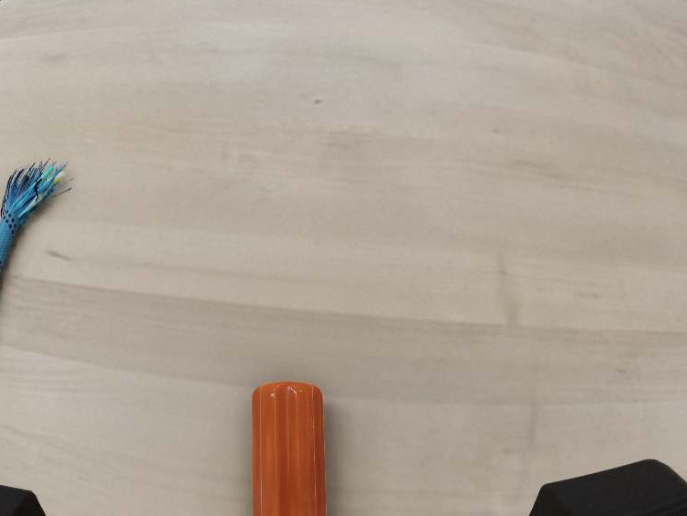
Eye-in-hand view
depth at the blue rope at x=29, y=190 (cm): 25
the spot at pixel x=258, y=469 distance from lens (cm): 17
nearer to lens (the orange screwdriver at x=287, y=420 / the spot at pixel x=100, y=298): orange screwdriver at x=287, y=420
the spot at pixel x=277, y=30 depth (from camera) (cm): 36
